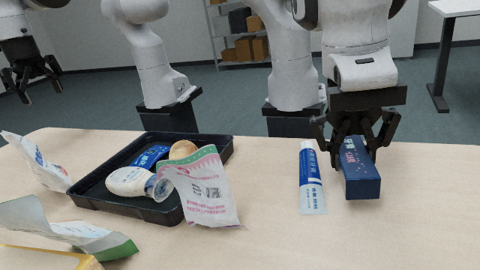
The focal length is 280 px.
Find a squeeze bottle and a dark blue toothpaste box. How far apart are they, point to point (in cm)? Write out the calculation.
Squeeze bottle: pixel (144, 185), depth ~ 55.0 cm
Dark blue toothpaste box: pixel (361, 173), depth ~ 42.7 cm
Gap in the image plane ~ 37.2 cm
Depth gap = 55.0 - 42.7 = 12.3 cm
Total distance = sqrt(gap in the image plane**2 + depth gap**2) = sqrt(37.2**2 + 12.3**2) = 39.2 cm
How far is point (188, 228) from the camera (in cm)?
48.6
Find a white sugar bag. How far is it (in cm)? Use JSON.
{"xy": [44, 169], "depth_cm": 55.8}
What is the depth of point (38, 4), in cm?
67.4
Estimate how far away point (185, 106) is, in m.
1.07
